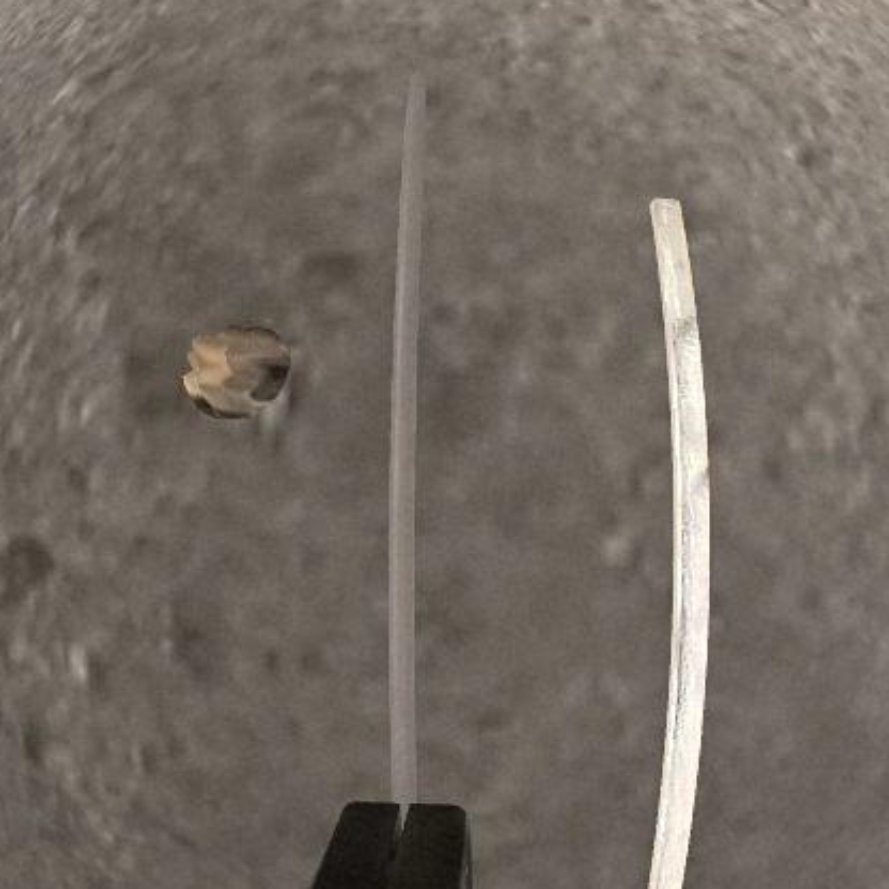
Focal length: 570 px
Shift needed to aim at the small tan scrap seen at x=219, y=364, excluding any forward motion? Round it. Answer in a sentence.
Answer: Shift 5 cm to the left and 8 cm up.
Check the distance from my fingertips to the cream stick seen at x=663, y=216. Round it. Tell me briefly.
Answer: My estimate: 15 cm.
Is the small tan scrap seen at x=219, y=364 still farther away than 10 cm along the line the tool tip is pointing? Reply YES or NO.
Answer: NO
